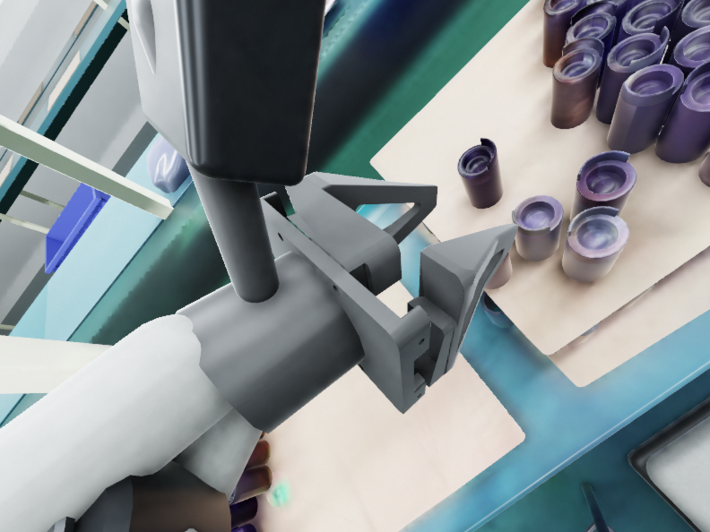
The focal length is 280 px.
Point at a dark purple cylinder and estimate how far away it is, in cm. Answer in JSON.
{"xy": [653, 82], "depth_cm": 18.1}
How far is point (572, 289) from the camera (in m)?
0.204
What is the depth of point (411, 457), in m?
0.283
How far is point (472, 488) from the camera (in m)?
0.255
